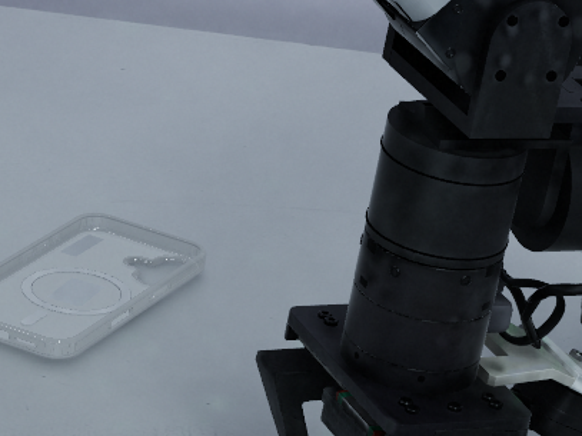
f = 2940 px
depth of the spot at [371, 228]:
1.16m
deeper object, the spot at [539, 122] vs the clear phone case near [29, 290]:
The clear phone case near [29, 290]
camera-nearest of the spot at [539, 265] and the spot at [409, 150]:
The spot at [409, 150]
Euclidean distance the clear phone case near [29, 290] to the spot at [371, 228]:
0.35m
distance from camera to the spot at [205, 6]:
1.87m
